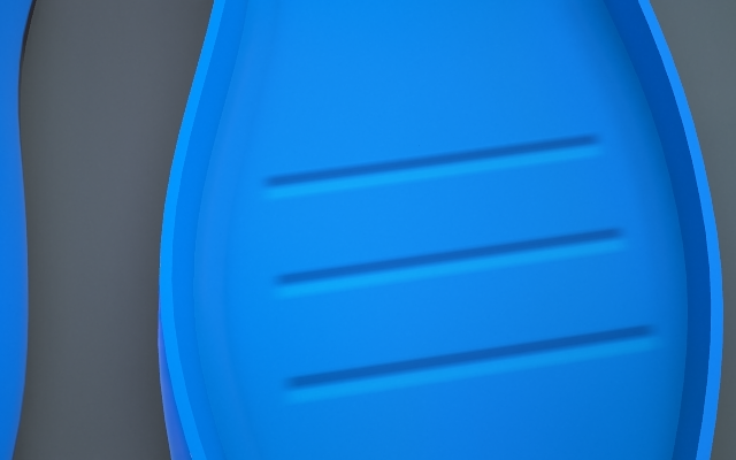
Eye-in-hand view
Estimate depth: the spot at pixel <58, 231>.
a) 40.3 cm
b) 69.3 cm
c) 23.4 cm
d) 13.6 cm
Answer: d
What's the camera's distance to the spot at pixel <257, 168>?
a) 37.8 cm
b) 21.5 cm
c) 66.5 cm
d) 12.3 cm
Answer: d
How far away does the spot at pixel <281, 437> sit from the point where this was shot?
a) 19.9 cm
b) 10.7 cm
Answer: b
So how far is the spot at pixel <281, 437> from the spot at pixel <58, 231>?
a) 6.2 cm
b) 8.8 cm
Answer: a
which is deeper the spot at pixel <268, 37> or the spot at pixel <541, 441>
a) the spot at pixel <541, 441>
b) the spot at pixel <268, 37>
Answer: b
